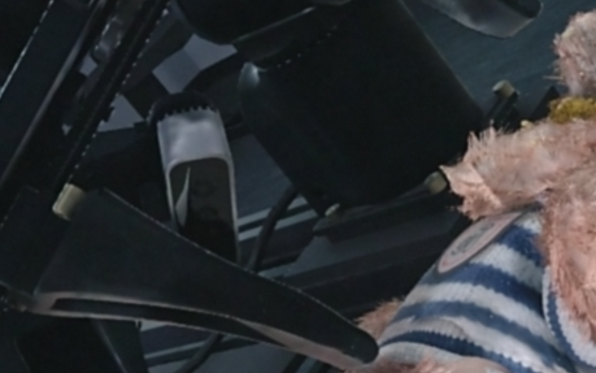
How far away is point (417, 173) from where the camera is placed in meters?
0.64

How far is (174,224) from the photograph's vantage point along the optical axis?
1.641 feet

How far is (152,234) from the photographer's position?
0.28 m

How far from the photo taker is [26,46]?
291 mm

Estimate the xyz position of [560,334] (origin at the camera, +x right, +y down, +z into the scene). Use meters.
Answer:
(0.068, 0.039, 0.370)

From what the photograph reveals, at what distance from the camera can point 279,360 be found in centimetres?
72.3

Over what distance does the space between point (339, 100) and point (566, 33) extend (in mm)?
184

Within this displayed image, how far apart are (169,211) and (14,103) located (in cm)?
22.4

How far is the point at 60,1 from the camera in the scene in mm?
281

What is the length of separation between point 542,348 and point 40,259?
144 millimetres

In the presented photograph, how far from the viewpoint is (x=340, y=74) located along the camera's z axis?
62.7cm

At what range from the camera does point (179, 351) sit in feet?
2.73

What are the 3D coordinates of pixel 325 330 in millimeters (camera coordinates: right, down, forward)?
(6, 30, 296)

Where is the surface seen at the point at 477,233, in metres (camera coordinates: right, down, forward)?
(0.054, 0.014, 0.428)

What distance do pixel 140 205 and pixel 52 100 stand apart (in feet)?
0.71

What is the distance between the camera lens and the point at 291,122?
2.177 feet
